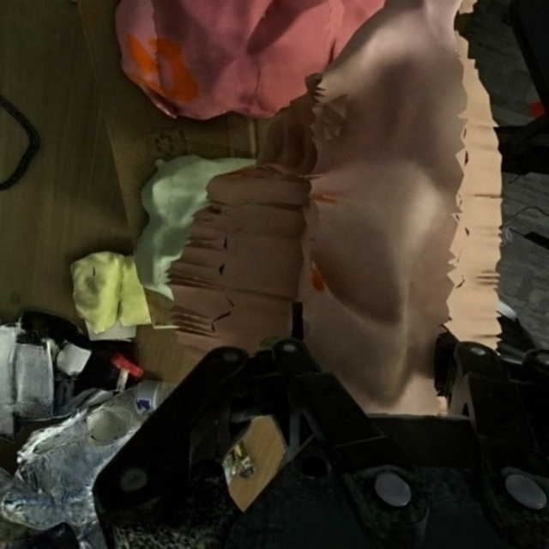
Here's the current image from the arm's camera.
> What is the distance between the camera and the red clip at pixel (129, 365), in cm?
81.5 centimetres.
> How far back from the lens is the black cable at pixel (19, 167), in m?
0.702 metres.
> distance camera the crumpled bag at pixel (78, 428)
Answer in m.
0.816 metres.
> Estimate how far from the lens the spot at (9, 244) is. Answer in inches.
30.0 inches.
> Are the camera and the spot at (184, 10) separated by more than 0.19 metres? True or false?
True.
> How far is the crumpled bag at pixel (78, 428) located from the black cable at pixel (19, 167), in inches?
21.4 inches.
